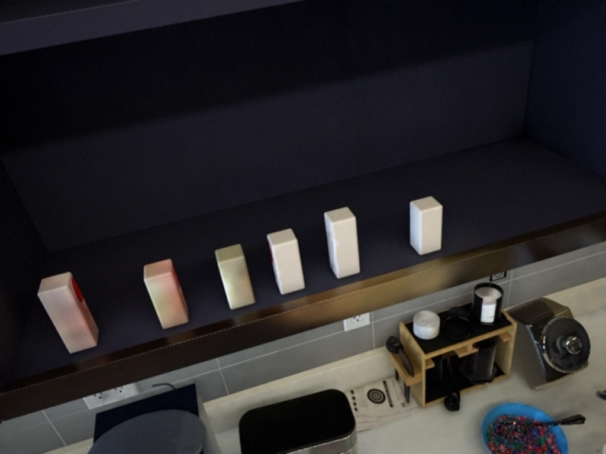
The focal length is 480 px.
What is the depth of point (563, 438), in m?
1.047
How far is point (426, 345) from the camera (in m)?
1.141
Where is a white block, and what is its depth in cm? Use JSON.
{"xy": [425, 208], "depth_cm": 68.5}
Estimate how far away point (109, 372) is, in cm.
62.0
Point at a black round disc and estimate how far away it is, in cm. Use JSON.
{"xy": [458, 327], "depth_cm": 116.8}
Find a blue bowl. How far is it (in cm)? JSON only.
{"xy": [516, 407], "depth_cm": 112.6}
